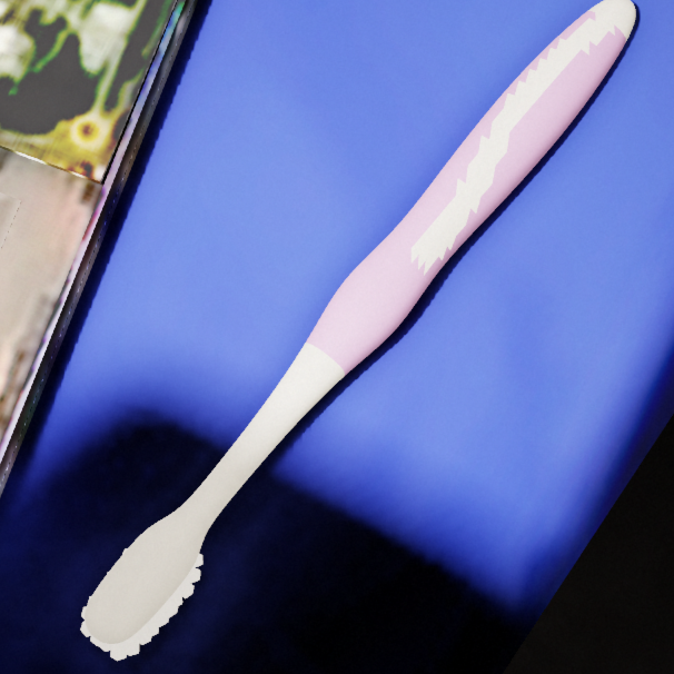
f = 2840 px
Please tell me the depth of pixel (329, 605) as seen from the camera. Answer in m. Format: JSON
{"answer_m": 0.588}

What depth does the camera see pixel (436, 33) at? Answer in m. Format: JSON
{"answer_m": 0.631}

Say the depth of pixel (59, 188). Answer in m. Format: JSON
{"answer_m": 0.608}

